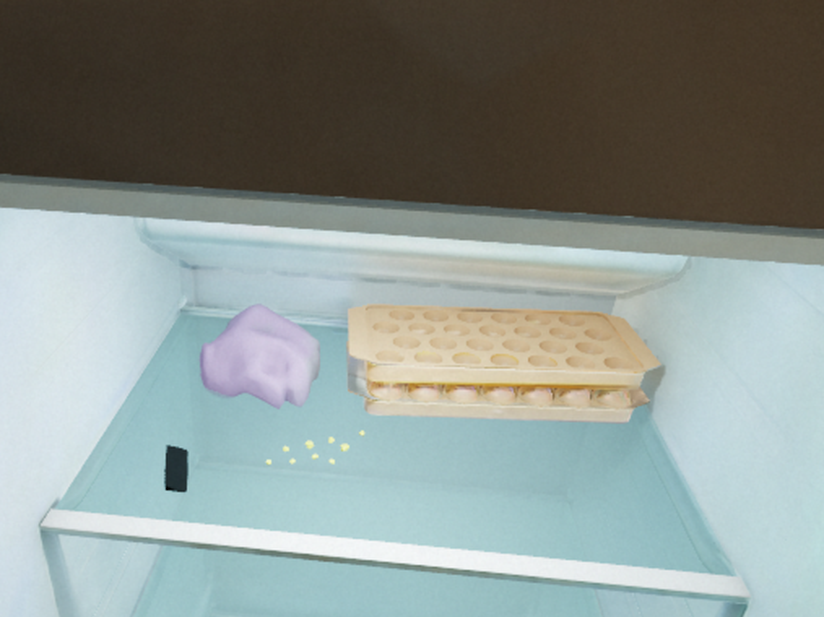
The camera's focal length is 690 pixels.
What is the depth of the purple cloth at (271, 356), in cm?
57.9
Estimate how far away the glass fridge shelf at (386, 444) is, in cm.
53.2
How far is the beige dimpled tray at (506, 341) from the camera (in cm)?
57.3
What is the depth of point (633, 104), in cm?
16.6
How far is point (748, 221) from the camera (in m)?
0.178
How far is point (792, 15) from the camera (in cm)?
15.3
